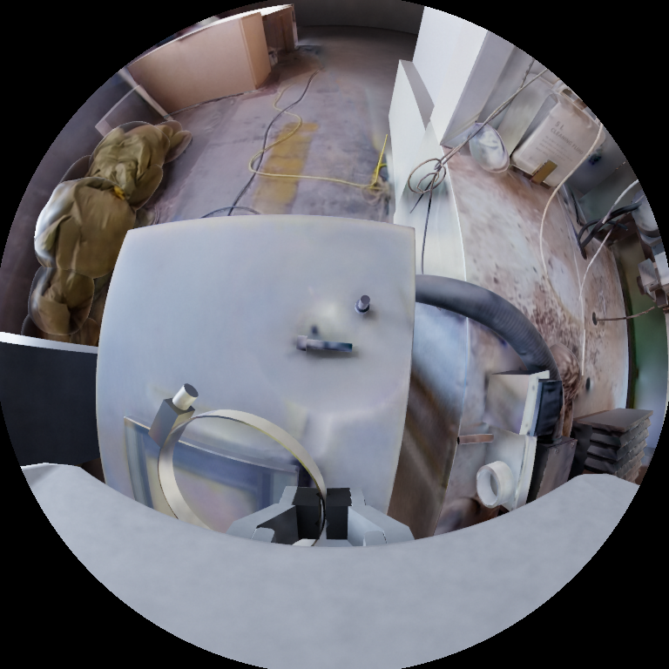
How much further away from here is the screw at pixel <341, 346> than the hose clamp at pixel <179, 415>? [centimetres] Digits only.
4.9
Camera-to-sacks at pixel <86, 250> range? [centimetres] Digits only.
69.1
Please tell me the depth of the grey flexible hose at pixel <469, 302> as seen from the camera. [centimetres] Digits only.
28.8
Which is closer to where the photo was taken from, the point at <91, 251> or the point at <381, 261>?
point at <381, 261>
